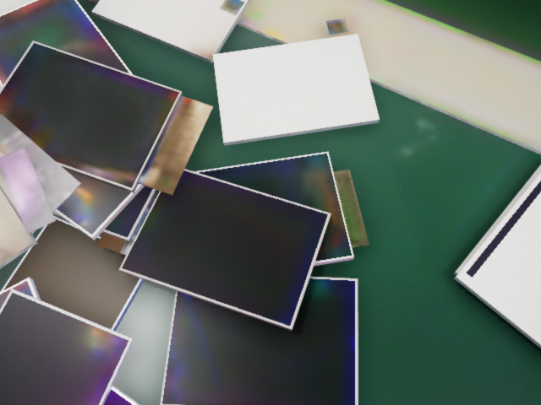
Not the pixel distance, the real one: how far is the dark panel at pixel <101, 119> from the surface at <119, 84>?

about 0.017 m

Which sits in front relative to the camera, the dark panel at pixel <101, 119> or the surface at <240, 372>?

the surface at <240, 372>

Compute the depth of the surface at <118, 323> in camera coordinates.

about 0.175 m

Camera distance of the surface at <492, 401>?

about 0.162 m

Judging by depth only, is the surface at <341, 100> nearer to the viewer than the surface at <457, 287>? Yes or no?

no

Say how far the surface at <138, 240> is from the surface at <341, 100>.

about 0.097 m

